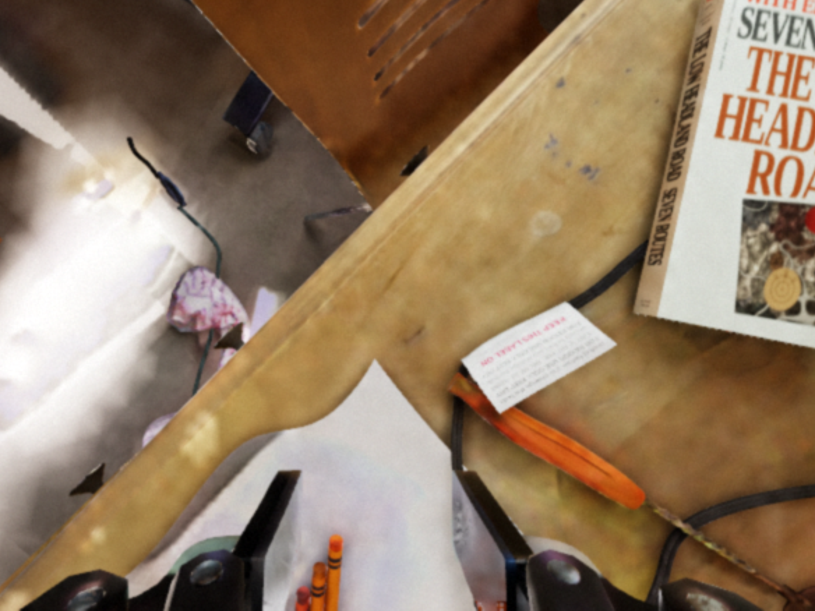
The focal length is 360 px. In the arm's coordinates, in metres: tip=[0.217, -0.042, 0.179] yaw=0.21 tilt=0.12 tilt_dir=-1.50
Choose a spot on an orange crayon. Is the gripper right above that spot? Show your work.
Orange crayon: pixel (330, 606)
Where the gripper would land: (370, 394)
Error right in the picture ≈ -0.022 m
Error up in the picture ≈ -0.120 m
Picture right, in the arm's axes = (cos(yaw), sin(yaw)) = (cos(0.21), sin(0.21)) = (0.978, 0.208)
Picture up, in the arm's axes = (-sin(yaw), cos(yaw)) = (-0.208, 0.978)
Move = error right × picture right + error up × picture up = -0.022 × (0.978, 0.208) + (-0.120) × (-0.208, 0.978) = (0.003, -0.122) m
Goal = tip + move = (0.217, -0.042) + (0.003, -0.122) = (0.220, -0.164) m
Distance to move = √(0.003² + (-0.122)²) = 0.122 m
Lined up (within 0.02 m)? 0.122 ≥ 0.02, so no
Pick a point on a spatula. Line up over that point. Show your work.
Spatula: pixel (606, 479)
Where the gripper would land: (370, 394)
Error right in the picture ≈ 0.124 m
Error up in the picture ≈ -0.044 m
Picture right, in the arm's axes = (cos(yaw), sin(yaw)) = (cos(0.21), sin(0.21)) = (0.978, 0.208)
Picture up, in the arm's axes = (-sin(yaw), cos(yaw)) = (-0.208, 0.978)
Move = error right × picture right + error up × picture up = 0.124 × (0.978, 0.208) + (-0.044) × (-0.208, 0.978) = (0.130, -0.017) m
Goal = tip + move = (0.217, -0.042) + (0.130, -0.017) = (0.347, -0.059) m
Distance to move = √(0.130² + (-0.017)²) = 0.131 m
Lined up already (within 0.02 m)? 0.131 ≥ 0.02, so no
